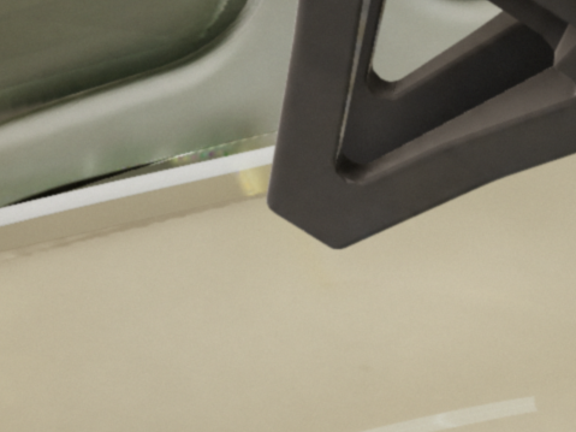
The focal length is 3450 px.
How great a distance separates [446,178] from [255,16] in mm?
310

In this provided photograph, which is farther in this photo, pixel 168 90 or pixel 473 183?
pixel 168 90

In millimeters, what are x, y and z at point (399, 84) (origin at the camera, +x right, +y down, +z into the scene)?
(18, -21, 562)

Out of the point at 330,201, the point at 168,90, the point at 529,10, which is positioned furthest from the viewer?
the point at 168,90

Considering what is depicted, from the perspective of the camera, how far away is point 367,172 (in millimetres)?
540

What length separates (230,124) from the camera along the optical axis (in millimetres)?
841

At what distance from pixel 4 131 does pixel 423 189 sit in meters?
0.30

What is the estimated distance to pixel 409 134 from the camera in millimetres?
562

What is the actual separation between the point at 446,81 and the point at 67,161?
0.28 metres

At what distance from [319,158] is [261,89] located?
0.31 meters

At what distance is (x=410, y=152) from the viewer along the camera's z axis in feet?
1.75

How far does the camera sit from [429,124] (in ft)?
1.84

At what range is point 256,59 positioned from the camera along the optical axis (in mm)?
840

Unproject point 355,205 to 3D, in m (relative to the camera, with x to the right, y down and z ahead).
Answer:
(0.011, -0.002, 0.542)

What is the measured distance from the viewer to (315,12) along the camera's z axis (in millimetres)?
515

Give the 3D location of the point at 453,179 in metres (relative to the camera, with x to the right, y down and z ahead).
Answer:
(0.026, -0.006, 0.532)

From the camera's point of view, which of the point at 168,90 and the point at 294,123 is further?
the point at 168,90

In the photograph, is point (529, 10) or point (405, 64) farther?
point (405, 64)

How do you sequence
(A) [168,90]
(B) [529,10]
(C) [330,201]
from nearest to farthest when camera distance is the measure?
(B) [529,10] → (C) [330,201] → (A) [168,90]

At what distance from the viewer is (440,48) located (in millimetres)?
857

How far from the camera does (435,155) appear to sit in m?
0.53

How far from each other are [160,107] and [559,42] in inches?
13.19
